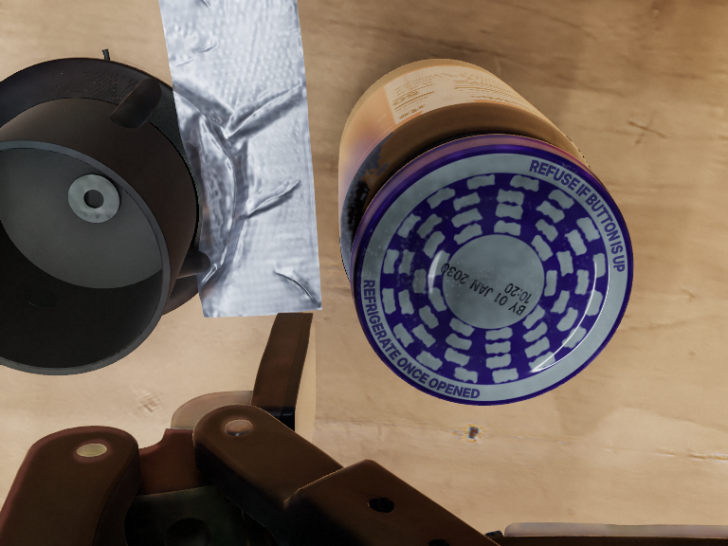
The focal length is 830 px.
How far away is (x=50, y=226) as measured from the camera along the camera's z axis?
12.53 inches

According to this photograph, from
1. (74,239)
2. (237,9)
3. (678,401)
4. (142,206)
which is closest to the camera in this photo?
(142,206)

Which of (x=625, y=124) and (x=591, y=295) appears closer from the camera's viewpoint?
(x=591, y=295)

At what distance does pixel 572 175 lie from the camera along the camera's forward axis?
0.18 meters

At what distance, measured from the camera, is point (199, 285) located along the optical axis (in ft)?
1.07

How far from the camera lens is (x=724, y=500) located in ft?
1.24

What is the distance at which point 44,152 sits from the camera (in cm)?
30.8

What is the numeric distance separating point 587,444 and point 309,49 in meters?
0.20

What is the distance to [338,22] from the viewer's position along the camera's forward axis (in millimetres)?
297

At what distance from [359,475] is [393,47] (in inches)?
9.06

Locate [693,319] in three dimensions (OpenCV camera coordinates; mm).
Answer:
(136, 19, 345)

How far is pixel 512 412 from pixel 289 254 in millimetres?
119

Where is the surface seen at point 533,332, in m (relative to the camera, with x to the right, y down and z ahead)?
(0.041, 0.014, 0.201)

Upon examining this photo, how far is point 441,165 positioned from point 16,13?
19.0 centimetres

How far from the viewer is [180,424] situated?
12.5 cm

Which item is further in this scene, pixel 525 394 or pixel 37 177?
pixel 37 177

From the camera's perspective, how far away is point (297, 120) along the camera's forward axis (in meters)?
0.31

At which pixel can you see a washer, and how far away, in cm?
(81,206), 31.2 cm
